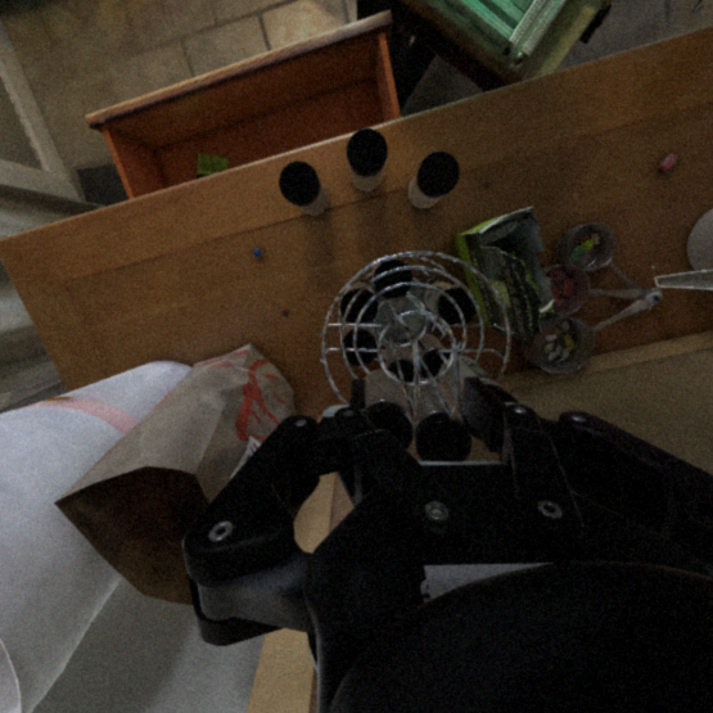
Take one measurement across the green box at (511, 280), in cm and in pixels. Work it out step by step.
Actual size ≈ 13.4 cm
Edges: (491, 219), (530, 335)
Size in the image = √((530 - 491)² + (335 - 219)²) = 122 px
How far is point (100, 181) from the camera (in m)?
1.250
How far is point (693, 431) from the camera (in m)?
0.295
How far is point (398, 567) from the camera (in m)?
0.060
